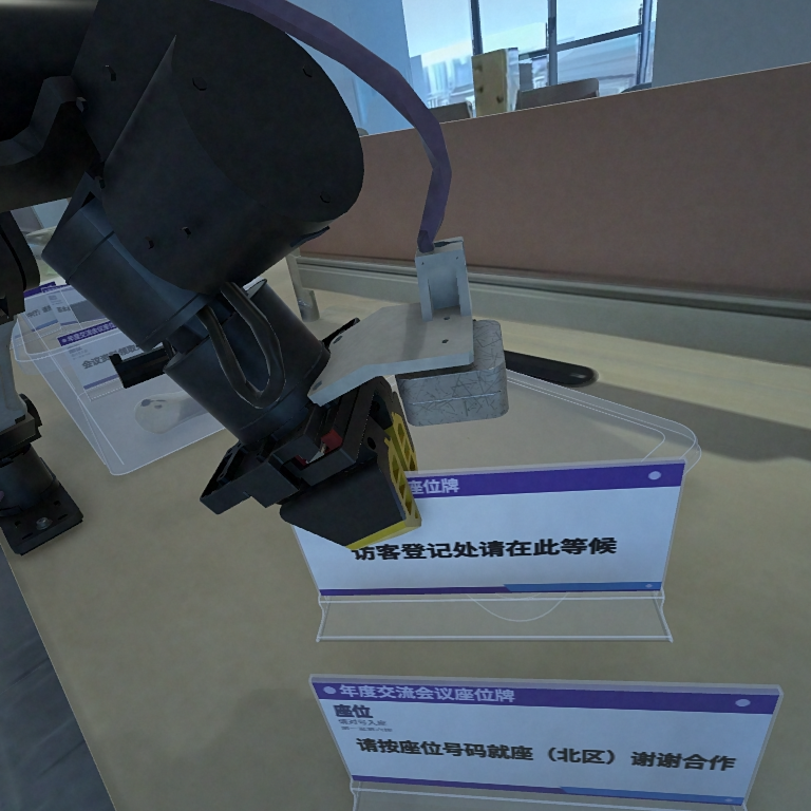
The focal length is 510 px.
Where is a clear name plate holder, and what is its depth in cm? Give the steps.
Pixel: (454, 573)
Opposite edges: (300, 548), (671, 549)
Size in pixels = sqrt((671 - 300)**2 + (549 - 548)**2) = 371 px
True size ~ 20.3 cm
Depth = focal length * true size / size in pixels = 510 * 20.3 / 371 = 27.9 cm
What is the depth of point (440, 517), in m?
0.271
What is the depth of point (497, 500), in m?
0.260
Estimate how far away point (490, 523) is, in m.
0.270
